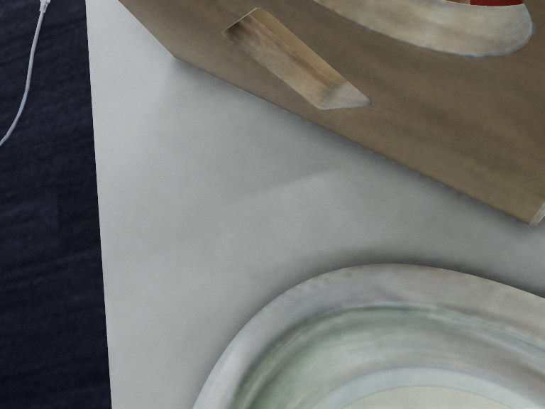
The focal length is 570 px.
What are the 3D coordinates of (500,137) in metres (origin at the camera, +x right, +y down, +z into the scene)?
(0.045, -0.013, 0.110)

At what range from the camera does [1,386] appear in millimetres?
1073

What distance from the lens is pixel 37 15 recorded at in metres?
1.255

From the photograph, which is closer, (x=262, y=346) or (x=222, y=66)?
(x=262, y=346)

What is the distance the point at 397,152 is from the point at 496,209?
3.3 centimetres

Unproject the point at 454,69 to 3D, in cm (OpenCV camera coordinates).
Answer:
(3.0, -2.2, 9.3)

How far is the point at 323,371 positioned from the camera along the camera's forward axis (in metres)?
0.163

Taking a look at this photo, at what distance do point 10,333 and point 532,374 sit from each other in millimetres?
1125

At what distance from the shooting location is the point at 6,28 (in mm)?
1275

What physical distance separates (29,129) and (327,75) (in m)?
1.151

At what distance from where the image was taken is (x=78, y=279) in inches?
42.33

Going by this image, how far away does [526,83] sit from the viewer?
0.085 m

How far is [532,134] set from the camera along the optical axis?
0.101 meters

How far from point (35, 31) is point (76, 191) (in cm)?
40.1

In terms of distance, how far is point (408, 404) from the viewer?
15.8cm

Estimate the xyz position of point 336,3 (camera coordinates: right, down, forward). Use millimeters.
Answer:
(11, -35, 98)

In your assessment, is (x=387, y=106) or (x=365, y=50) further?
(x=387, y=106)

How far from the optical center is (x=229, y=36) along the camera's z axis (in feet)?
0.487

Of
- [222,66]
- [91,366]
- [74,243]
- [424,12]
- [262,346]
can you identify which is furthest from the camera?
[74,243]

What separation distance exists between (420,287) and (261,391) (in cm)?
5.4

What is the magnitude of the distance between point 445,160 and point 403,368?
0.196ft

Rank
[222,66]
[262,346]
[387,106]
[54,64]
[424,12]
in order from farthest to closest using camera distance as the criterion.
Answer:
1. [54,64]
2. [222,66]
3. [262,346]
4. [387,106]
5. [424,12]

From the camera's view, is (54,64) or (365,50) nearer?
(365,50)
